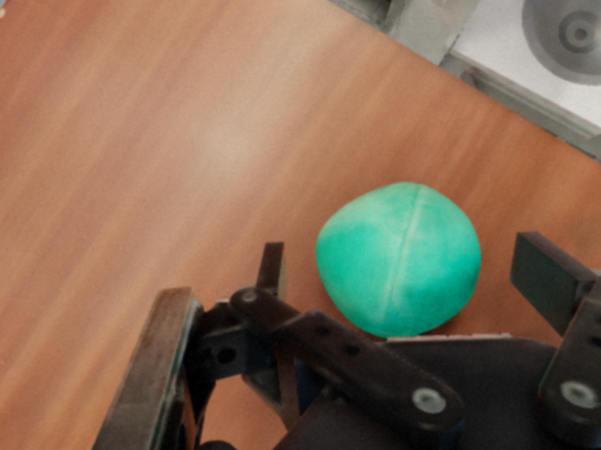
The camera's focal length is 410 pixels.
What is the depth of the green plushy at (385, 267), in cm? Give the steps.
Physical size ≈ 5.8 cm
Edge pixels: (329, 296), (472, 224)
Size in the image = √((472 - 329)² + (296 - 224)²) = 160 px
Depth = focal length × physical size / size in the image = 410 × 5.8 / 160 = 14.9 cm
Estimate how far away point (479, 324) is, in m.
0.195
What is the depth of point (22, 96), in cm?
21.3
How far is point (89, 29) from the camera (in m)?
0.212
